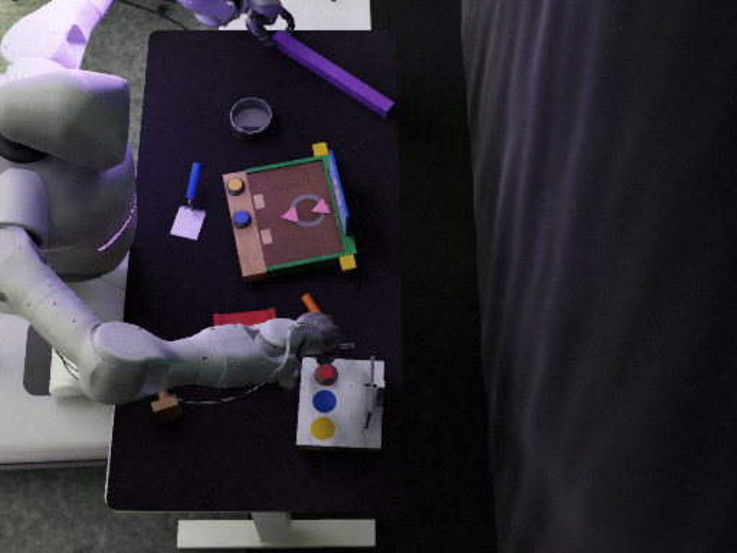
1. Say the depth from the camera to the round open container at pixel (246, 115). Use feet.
8.3 feet
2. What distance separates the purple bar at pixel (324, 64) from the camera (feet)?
8.5 feet
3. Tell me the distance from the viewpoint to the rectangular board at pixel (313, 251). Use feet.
7.8 feet
